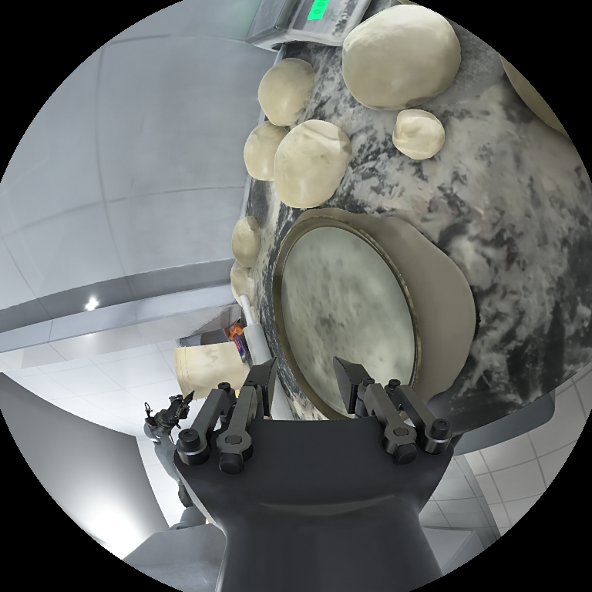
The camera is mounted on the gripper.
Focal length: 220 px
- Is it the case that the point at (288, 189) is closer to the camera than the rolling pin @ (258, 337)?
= Yep
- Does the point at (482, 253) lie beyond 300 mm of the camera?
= Nope
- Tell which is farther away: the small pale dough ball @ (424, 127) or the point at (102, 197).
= point at (102, 197)
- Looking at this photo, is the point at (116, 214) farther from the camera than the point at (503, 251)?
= Yep
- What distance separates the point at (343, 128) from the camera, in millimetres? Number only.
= 268
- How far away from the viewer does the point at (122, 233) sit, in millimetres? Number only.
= 565
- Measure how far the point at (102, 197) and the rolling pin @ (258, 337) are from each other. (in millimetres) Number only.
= 707
